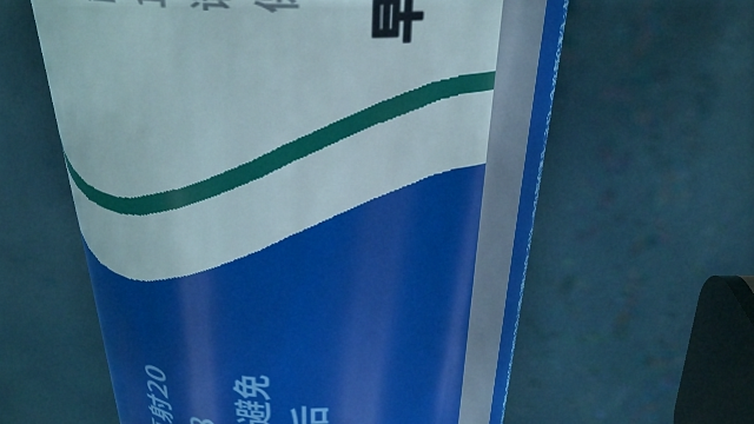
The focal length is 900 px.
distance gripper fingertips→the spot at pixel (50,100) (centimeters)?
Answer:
Approximately 4.2 centimetres.
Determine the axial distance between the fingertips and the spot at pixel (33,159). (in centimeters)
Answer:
Approximately 2.6 centimetres.
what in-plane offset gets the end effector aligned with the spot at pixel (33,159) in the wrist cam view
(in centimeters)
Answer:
Left by 3.3 centimetres; up by 0.7 centimetres.
